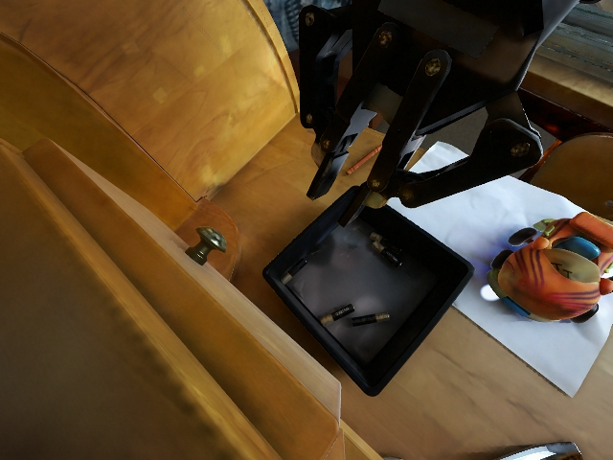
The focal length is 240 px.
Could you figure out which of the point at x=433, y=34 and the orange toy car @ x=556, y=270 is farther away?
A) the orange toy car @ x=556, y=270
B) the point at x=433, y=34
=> A
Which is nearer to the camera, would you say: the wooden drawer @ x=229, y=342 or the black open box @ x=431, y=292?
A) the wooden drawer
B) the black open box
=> A
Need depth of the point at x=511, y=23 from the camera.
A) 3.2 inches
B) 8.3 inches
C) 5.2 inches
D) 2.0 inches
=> A
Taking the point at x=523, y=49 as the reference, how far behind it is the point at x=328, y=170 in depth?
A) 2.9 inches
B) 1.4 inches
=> A
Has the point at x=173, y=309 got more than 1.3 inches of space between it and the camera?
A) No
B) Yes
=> B
